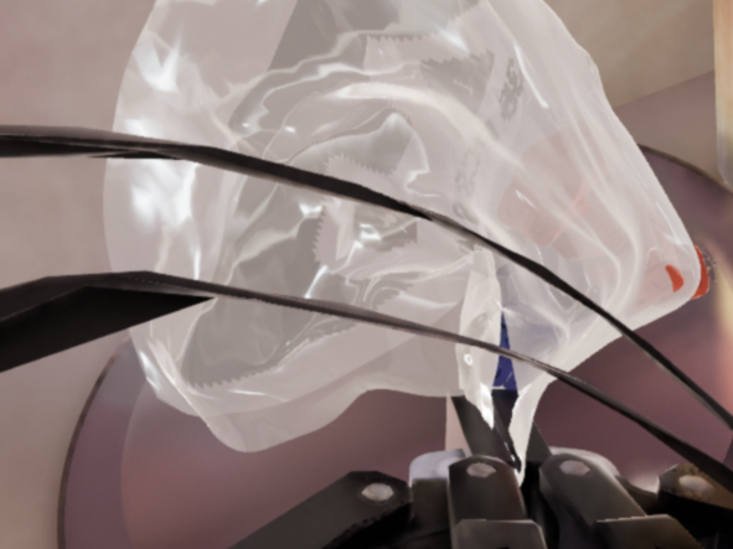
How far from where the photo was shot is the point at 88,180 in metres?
0.406

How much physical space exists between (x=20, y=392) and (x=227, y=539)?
0.196m

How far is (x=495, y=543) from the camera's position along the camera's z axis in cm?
9.4

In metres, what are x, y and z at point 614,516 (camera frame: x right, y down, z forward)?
(0.037, 0.037, 0.107)

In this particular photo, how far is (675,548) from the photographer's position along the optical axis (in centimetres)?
9.3

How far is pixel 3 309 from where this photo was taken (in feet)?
0.206

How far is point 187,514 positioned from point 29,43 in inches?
9.78

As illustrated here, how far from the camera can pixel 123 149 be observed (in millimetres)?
87

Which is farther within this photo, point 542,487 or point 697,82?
point 697,82

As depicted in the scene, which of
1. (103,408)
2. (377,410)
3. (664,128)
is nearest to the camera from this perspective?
(377,410)

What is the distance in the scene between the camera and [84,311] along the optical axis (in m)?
0.069

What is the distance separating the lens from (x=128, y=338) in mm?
366

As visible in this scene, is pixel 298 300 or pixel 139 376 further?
pixel 139 376

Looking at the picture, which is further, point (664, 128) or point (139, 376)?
point (664, 128)

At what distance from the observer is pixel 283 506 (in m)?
0.258

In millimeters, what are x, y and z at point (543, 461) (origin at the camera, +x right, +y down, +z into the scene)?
(32, 34, 130)

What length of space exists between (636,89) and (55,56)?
13.12 inches

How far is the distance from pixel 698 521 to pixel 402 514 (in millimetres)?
47

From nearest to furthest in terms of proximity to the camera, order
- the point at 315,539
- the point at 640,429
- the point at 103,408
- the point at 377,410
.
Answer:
the point at 315,539
the point at 640,429
the point at 377,410
the point at 103,408

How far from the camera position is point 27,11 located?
356 millimetres

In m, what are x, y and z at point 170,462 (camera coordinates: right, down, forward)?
(-0.080, 0.077, 0.294)

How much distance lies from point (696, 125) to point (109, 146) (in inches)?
15.14

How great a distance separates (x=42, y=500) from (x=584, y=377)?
0.237m
